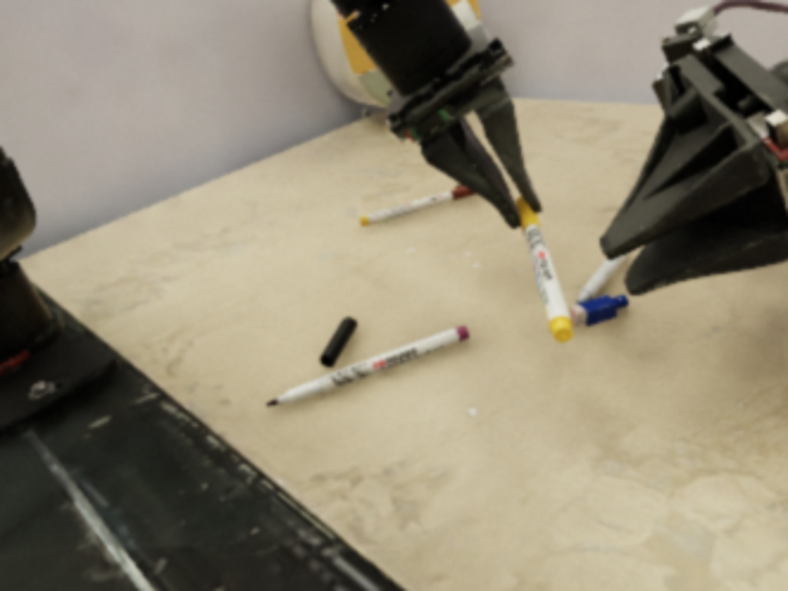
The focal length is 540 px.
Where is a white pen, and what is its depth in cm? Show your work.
Location: (315, 384)
Endpoints: (267, 404), (467, 331)
Apparent size = √((467 - 267)² + (404 - 331)²) = 213 px
Physical size ≈ 13.5 cm
Depth = focal length · physical size / apparent size = 540 · 13.5 / 213 = 34.2 cm
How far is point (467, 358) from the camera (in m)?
0.357
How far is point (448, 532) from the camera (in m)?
0.252
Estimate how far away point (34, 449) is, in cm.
32.9
